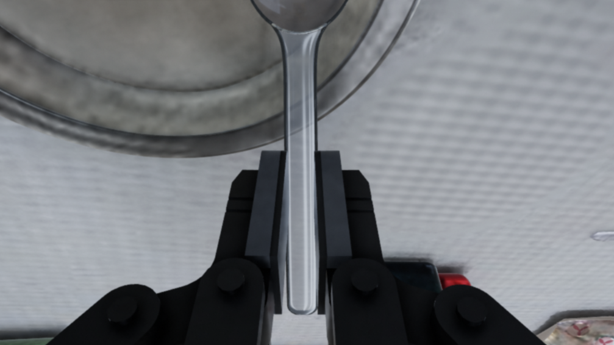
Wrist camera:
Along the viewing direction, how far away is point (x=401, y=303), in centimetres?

8.1 cm.

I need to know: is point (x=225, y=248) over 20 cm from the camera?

No.

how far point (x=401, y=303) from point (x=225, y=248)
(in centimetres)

3.8 cm.

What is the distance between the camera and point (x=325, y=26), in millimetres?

104 mm.

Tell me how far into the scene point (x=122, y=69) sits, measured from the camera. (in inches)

5.2 in.

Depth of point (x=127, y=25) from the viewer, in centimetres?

12.0 cm.

